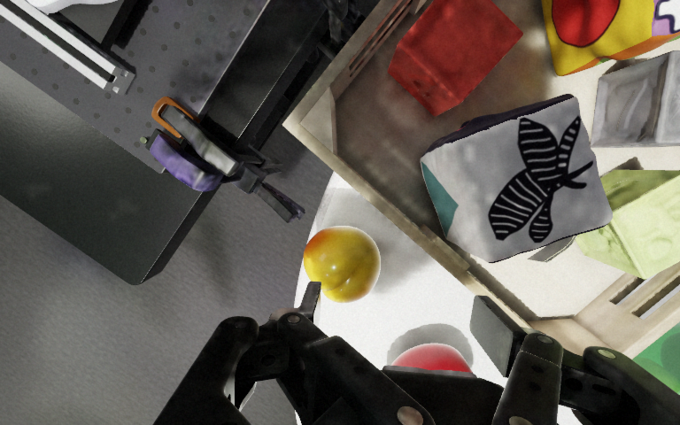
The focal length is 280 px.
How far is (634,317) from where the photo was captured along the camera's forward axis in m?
0.217

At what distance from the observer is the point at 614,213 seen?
186mm

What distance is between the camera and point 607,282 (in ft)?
0.813

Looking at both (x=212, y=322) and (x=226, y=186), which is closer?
(x=226, y=186)

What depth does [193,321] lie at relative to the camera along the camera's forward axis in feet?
4.811

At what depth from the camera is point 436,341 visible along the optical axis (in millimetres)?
270

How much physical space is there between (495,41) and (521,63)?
0.220ft

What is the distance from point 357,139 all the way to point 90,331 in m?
1.964

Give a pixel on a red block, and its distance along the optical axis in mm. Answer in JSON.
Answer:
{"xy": [456, 36], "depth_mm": 175}

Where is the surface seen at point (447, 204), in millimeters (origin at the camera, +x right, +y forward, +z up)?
(75, 198, 5)

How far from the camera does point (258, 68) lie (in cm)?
30.4

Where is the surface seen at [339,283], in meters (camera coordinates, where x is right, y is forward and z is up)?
(0.000, 0.204, -0.051)

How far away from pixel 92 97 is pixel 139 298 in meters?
1.496

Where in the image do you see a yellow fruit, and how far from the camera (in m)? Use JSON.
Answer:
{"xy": [326, 255], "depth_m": 0.201}

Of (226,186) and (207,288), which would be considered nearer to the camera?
(226,186)

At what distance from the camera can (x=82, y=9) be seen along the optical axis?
10.29 inches

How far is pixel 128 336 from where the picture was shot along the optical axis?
1500 millimetres

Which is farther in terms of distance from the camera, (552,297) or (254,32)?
(254,32)

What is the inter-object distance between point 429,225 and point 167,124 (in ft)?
0.897
